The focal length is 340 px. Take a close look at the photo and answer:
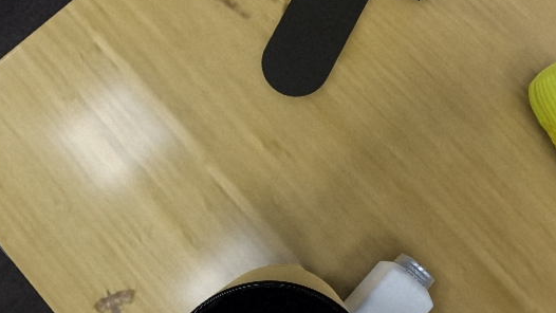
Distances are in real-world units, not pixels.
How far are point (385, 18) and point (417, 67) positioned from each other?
44 mm

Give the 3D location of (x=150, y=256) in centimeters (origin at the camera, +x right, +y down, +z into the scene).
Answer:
(-8.8, 7.2, 23.9)

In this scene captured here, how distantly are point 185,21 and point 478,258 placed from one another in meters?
0.273

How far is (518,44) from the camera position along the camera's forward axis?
0.250m

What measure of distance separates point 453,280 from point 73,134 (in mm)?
291

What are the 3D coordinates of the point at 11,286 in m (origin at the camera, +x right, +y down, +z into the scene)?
(-0.822, 0.411, 1.069)

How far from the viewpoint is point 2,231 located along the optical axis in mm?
249

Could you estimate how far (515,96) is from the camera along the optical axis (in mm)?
244

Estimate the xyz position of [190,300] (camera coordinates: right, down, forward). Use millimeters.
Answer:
(-59, 102, 232)

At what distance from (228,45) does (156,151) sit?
9.4 centimetres

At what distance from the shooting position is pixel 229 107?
25.5 cm

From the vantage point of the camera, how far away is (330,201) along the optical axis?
0.782 ft

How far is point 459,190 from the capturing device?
0.768ft

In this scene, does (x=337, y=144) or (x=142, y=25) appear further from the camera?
(x=142, y=25)

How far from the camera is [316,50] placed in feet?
0.841

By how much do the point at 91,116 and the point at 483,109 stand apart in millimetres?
286

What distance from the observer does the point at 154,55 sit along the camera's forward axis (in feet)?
0.871

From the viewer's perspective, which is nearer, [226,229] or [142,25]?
[226,229]

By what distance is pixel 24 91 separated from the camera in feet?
0.874

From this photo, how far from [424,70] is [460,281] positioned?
154mm
